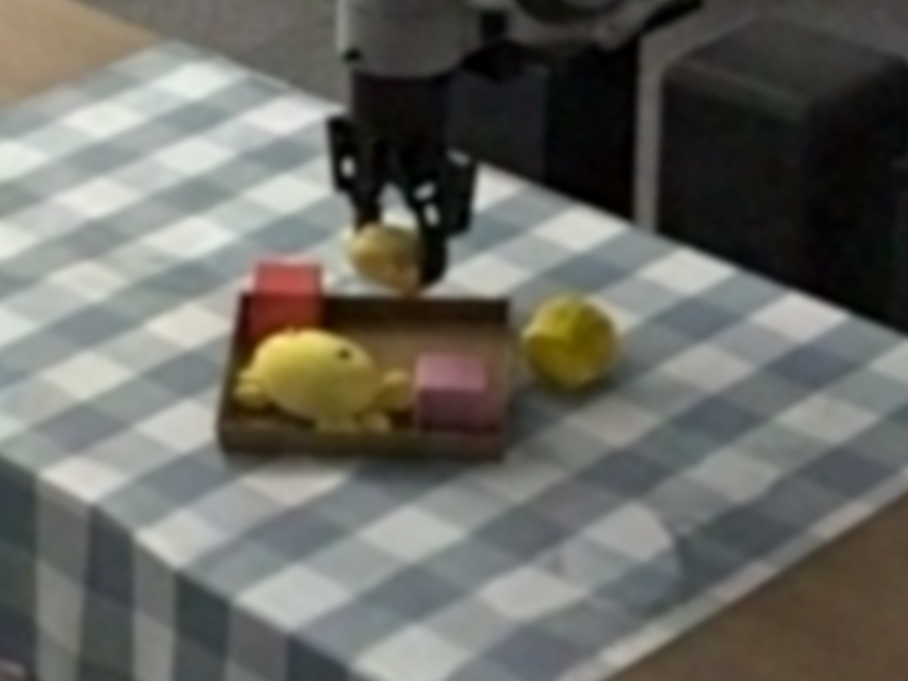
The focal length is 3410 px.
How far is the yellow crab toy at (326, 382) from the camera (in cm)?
240.4
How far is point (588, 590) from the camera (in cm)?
221.4
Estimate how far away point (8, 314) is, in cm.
258.5
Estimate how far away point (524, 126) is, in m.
3.011
